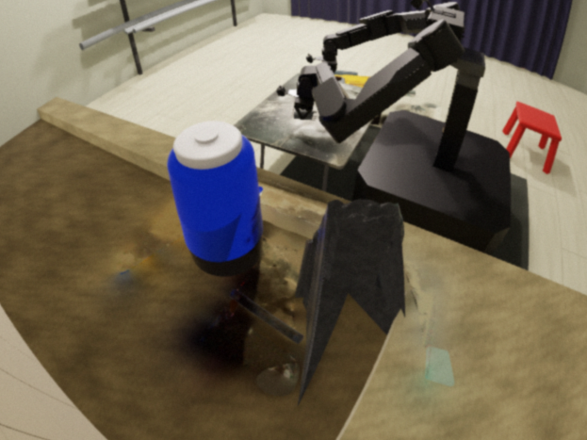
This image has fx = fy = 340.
<question>how far away is the pale teal sheet at (433,365) from the camera in this shot
(in inches) Answer in JSON.</question>
<answer>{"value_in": 30.8}</answer>
<question>What's the distance to the blue water jug at (209,223) from the camera position? (in inches) Answer in JSON.</question>
<answer>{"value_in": 33.8}</answer>
<question>Which one is more distant from the lens: the red stool at (547,124) or the dark pipe at (291,335)? Answer in JSON.</question>
<answer>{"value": "red stool"}</answer>
<question>How far is the point at (314,361) from where the picture was taken? (in inches) Answer in JSON.</question>
<answer>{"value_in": 34.4}</answer>
<question>Please tell me the depth of the point at (234,176) as seen from the camera. (in inches) Answer in JSON.</question>
<answer>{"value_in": 30.8}</answer>
<question>the depth at the point at (321,99)? (in inches) Answer in JSON.</question>
<answer>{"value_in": 35.7}</answer>
<question>Let me know the depth of the point at (487,216). (in inches) Answer in JSON.</question>
<answer>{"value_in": 41.8}</answer>
